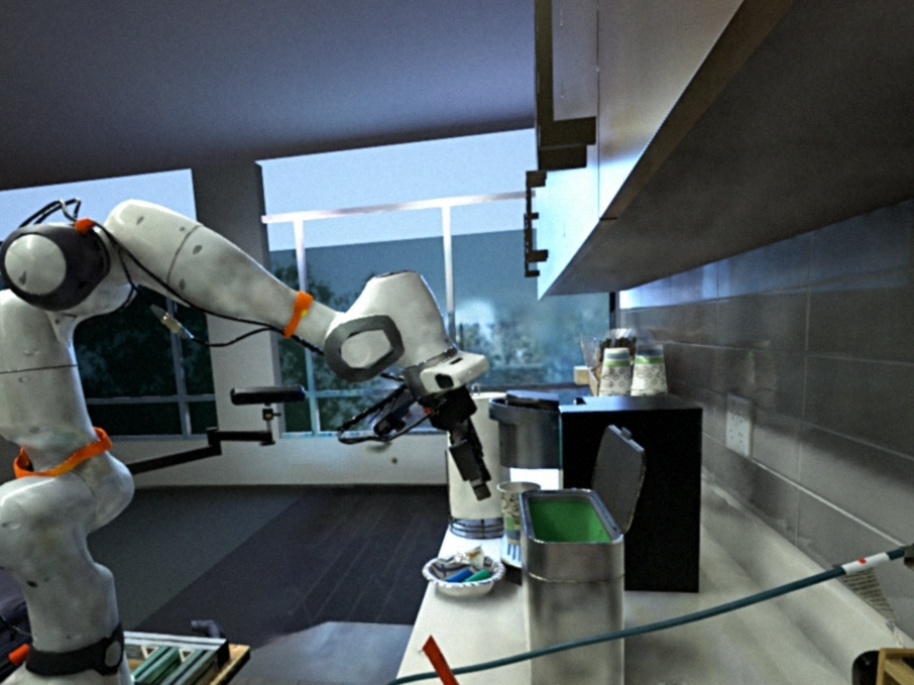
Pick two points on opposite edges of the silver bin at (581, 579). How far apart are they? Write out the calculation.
Real span ≈ 14.2 cm
Opposite edges: (520, 539), (623, 539)
Span in the image = 623 - 520 = 103 px
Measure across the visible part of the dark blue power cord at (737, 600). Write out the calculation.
Real span ≈ 47.6 cm
Opposite edges: (467, 673), (903, 556)
Span in the image = √((903 - 467)² + (673 - 556)²) = 451 px
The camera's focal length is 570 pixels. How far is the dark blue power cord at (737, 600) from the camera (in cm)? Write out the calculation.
Depth = focal length · real span / span in the image = 570 · 47.6 / 451 = 60.2 cm
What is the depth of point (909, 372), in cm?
64.5
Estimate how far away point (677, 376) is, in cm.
159.1
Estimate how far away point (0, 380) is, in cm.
74.2
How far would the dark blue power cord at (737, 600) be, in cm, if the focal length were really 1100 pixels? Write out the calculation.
Depth = focal length · real span / span in the image = 1100 · 47.6 / 451 = 116.1 cm
